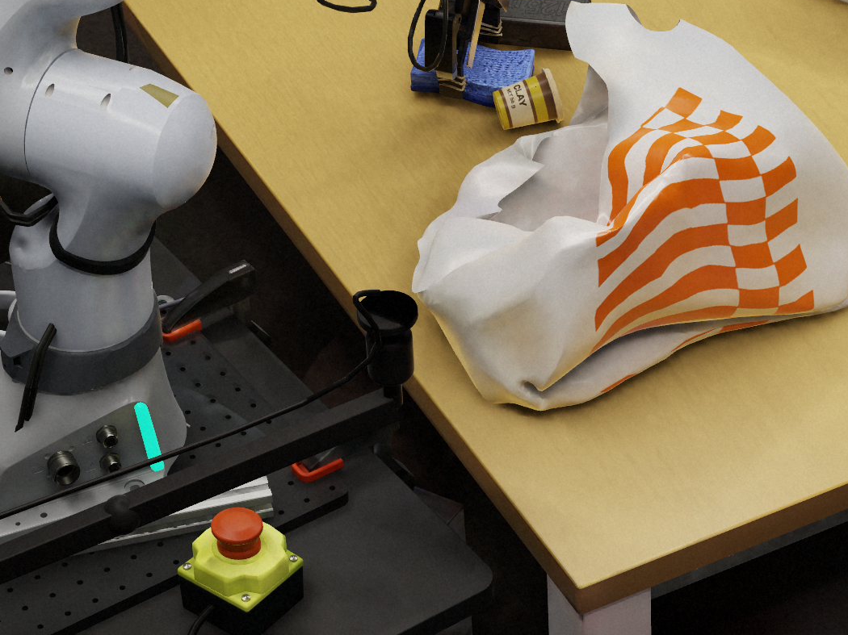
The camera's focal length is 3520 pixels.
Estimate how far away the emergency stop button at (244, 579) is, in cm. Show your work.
True size ≈ 9.7 cm
Edges: (195, 540), (286, 613)
Apparent size = sqrt((286 - 195)^2 + (613 - 540)^2) = 117 px
Depth = focal length * true size / apparent size = 3520 * 9.7 / 117 = 291.8 cm
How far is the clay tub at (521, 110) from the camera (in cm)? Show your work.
True size ≈ 4.0 cm
Edges: (518, 82), (530, 124)
Apparent size = sqrt((530 - 518)^2 + (124 - 82)^2) = 44 px
Depth = focal length * true size / apparent size = 3520 * 4.0 / 44 = 320.0 cm
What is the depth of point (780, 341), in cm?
298.0
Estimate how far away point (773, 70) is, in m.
3.28
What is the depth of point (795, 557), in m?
3.12
